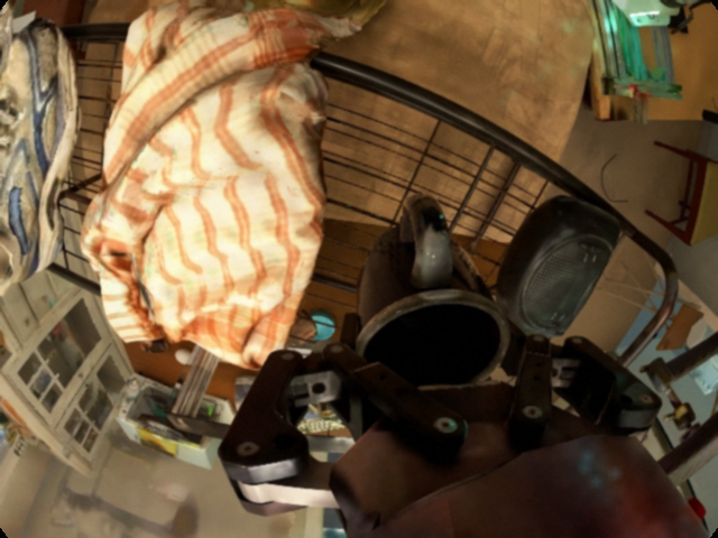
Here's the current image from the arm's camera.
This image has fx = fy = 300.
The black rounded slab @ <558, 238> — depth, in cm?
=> 19.5
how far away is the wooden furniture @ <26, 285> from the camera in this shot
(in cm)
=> 94.0
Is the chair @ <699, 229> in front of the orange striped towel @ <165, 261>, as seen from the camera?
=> no
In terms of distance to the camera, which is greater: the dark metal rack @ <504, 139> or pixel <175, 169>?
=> dark metal rack @ <504, 139>
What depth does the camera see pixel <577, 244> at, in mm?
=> 194
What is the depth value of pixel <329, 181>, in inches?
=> 20.7
